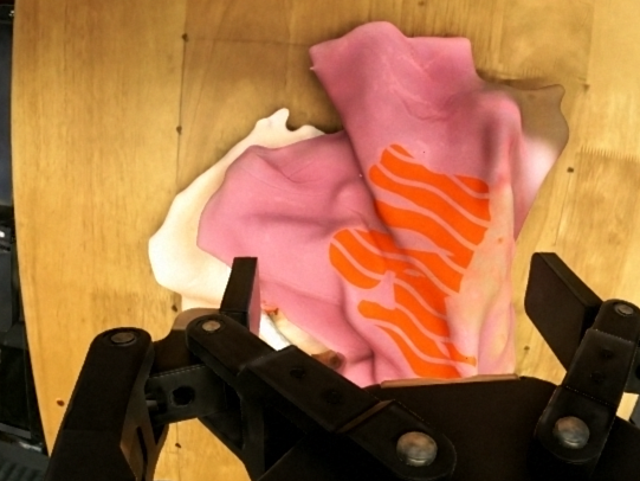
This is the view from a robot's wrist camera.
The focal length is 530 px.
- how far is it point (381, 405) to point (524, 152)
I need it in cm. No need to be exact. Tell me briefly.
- I'd say 30cm.
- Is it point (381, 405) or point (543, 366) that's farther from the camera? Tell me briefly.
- Looks like point (543, 366).
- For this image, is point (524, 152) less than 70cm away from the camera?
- yes
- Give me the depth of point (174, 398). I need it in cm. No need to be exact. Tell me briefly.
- Close to 11cm.
